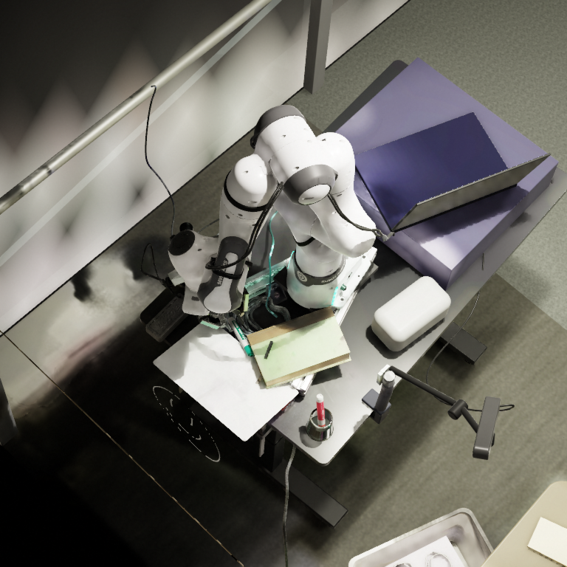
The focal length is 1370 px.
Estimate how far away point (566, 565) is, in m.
3.34
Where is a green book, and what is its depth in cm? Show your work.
Location: (324, 334)
Opposite edges: (256, 362), (341, 332)
Size in the image = sqrt((341 - 256)^2 + (362 - 332)^2) = 90 px
Actual size ≈ 21.8 cm
Depth = focal length * actual size / size in the image = 1370 * 21.8 / 90 = 331.8 cm
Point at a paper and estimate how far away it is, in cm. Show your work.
Location: (542, 538)
Opposite edges: (546, 556), (560, 526)
Size in the image = sqrt((560 - 546)^2 + (556 - 526)^2) = 33 px
Actual size ≈ 8.6 cm
Depth = focal length * actual size / size in the image = 1370 * 8.6 / 33 = 357.0 cm
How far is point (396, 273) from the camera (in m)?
3.49
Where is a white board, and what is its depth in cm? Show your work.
Location: (225, 365)
Opposite edges: (180, 338), (272, 417)
Size in the image = sqrt((272 - 180)^2 + (417 - 338)^2) = 121 px
Actual size ≈ 30.0 cm
Depth = focal length * actual size / size in the image = 1370 * 30.0 / 121 = 339.7 cm
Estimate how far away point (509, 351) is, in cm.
446.3
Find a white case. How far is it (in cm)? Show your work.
Location: (417, 299)
Opposite edges: (378, 337), (443, 289)
Size in the image = sqrt((443 - 378)^2 + (337 - 289)^2) = 81 px
Actual size ≈ 19.7 cm
Depth = focal length * actual size / size in the image = 1370 * 19.7 / 81 = 333.2 cm
